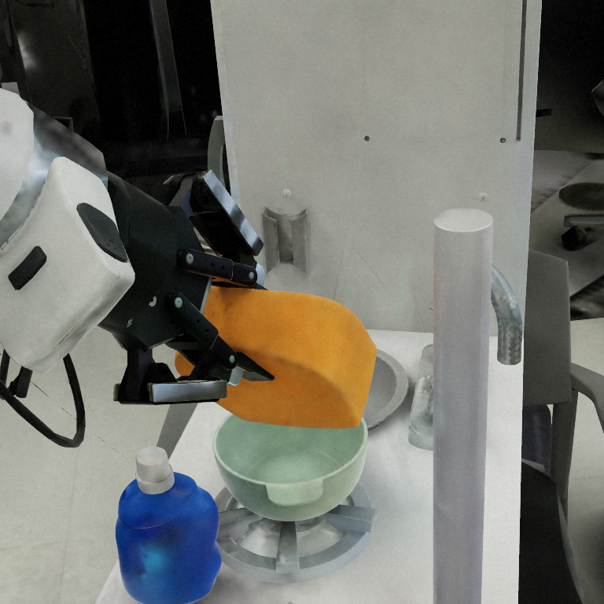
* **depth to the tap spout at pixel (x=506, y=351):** 0.813 m.
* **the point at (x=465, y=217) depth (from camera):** 0.426 m.
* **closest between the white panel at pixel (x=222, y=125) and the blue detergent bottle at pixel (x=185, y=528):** The blue detergent bottle.
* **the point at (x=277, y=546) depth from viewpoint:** 0.760 m.
